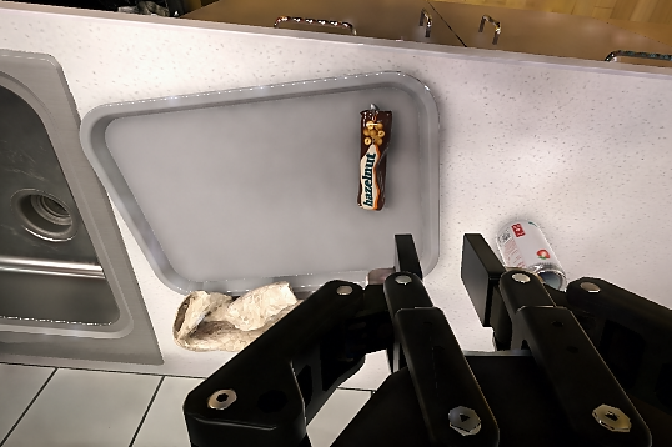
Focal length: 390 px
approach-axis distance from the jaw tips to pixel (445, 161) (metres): 0.320
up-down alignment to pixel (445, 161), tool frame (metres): down by 0.029
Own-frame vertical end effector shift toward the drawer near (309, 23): up
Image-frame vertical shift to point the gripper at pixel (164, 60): up
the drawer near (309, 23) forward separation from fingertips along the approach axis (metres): 0.403
